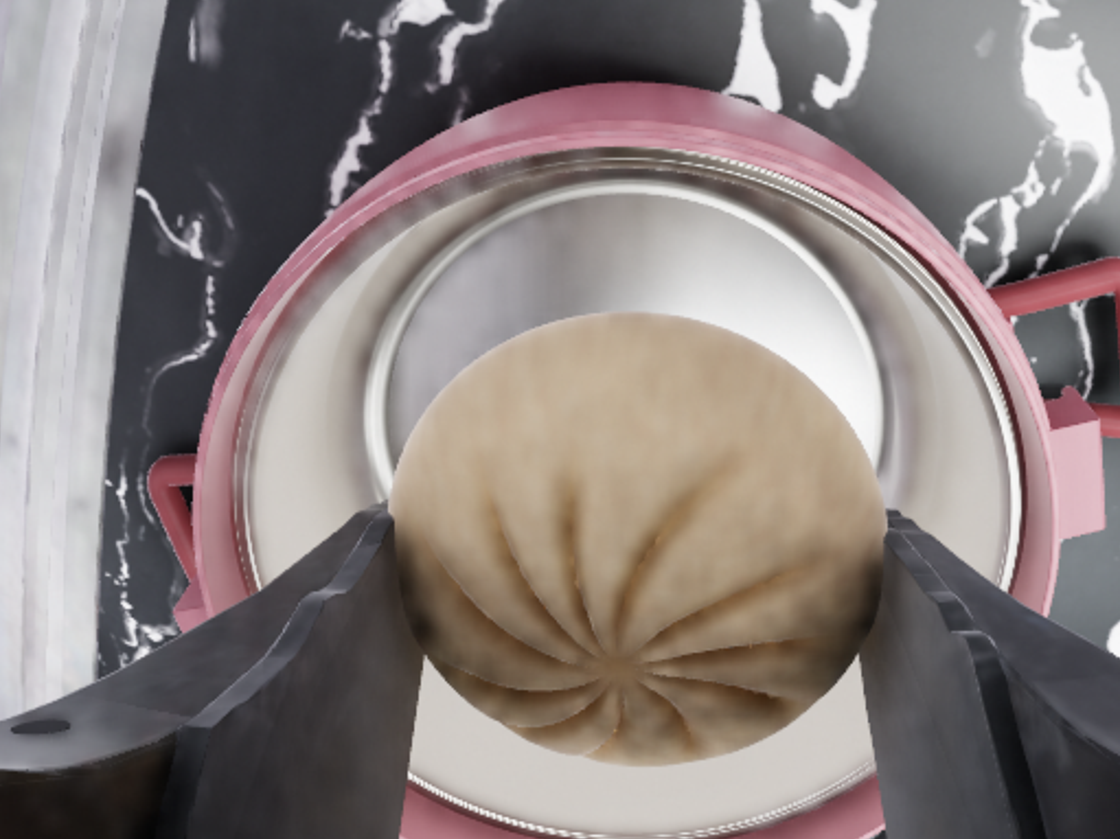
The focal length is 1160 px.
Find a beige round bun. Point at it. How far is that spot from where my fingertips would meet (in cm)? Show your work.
Where the fingertips would meet: pixel (633, 496), depth ≈ 14.1 cm
Beige round bun: pixel (632, 529), depth ≈ 11.5 cm
Ahead = object depth − fingertip depth = 11.5 − 14.1 = -2.6 cm
Right of the fingertips ≈ 0.0 cm
Down from the fingertips ≈ 0.5 cm
Straight-line distance = √(ahead² + right² + down²) = √((-2.6)² + 0.0² + 0.5²) = 2.6 cm
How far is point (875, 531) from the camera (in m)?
0.126
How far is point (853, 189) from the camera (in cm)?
15.6
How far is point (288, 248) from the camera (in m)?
0.223
